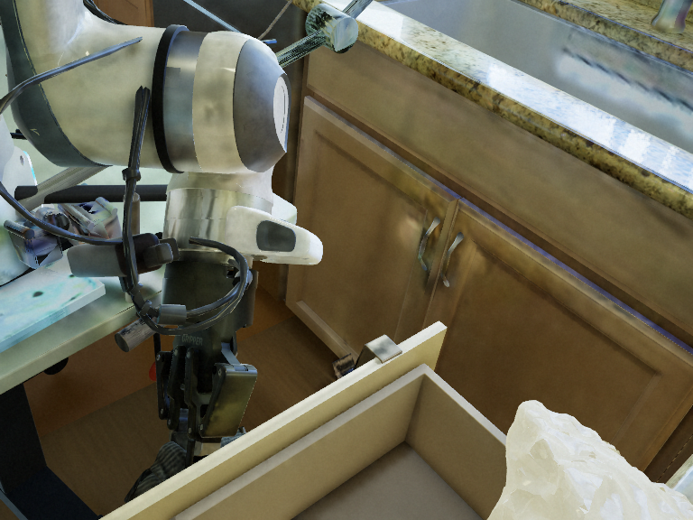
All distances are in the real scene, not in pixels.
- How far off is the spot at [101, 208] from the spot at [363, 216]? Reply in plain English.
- The real-world distance between the spot at [363, 216] and the spot at [101, 208] is approximately 695 mm.
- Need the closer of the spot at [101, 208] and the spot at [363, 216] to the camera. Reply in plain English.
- Of the spot at [101, 208] and the spot at [363, 216], the lower depth value goes to the spot at [101, 208].
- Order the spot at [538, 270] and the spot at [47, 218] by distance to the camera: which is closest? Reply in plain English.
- Of the spot at [538, 270] and the spot at [47, 218], the one in front from the camera's view is the spot at [47, 218].
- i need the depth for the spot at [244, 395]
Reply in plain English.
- The spot at [244, 395] has a depth from the camera of 475 mm.
